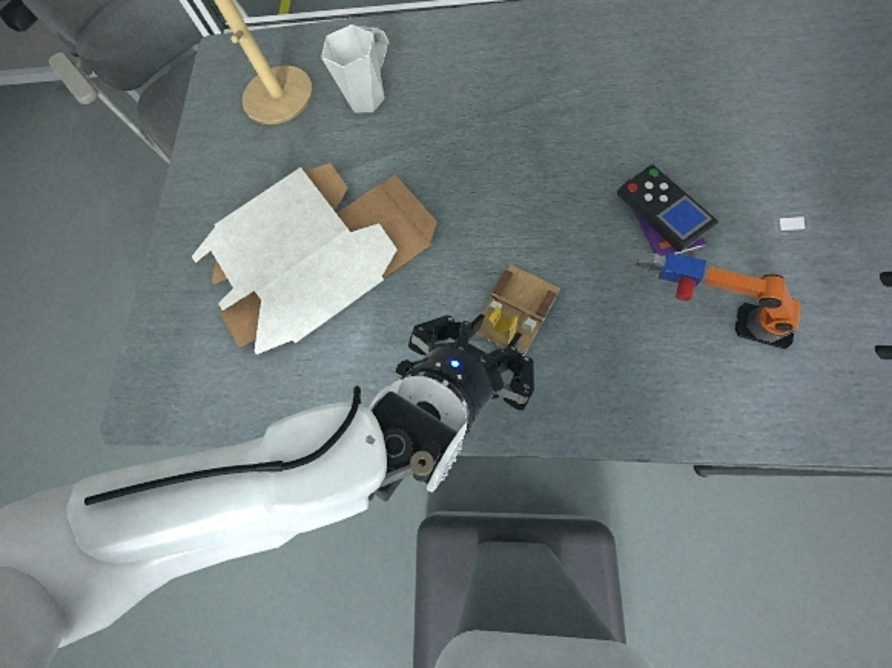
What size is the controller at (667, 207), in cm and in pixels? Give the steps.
Actual span ≈ 11.5 cm
Edge pixels: (632, 176), (700, 237)
Apparent span = √((700 − 632)² + (237 − 176)²) = 91 px
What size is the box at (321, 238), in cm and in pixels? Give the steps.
Actual span ≈ 30.2 cm
Edge pixels: (219, 307), (403, 184)
Apparent span = √((403 − 219)² + (307 − 184)²) = 221 px
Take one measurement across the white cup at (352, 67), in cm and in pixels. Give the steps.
Actual span ≈ 7.8 cm
Edge pixels: (327, 66), (380, 70)
Apparent span = √((380 − 327)² + (70 − 66)²) = 53 px
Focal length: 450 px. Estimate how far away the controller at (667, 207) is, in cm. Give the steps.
Depth = focal length × actual span ÷ apparent span = 450 × 11.5 ÷ 91 = 56.9 cm
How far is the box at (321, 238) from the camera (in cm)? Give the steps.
Depth = focal length × actual span ÷ apparent span = 450 × 30.2 ÷ 221 = 61.5 cm
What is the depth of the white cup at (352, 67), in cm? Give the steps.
Depth = focal length × actual span ÷ apparent span = 450 × 7.8 ÷ 53 = 66.2 cm
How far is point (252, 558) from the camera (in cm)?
135.5
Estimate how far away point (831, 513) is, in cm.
121.3
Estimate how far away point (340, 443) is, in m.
0.31
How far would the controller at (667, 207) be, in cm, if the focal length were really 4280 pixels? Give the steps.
Depth = focal length × actual span ÷ apparent span = 4280 × 11.5 ÷ 91 = 540.9 cm
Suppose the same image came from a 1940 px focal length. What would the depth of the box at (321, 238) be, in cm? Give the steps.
Depth = focal length × actual span ÷ apparent span = 1940 × 30.2 ÷ 221 = 265.1 cm
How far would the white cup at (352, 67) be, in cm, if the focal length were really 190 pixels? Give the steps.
Depth = focal length × actual span ÷ apparent span = 190 × 7.8 ÷ 53 = 28.0 cm
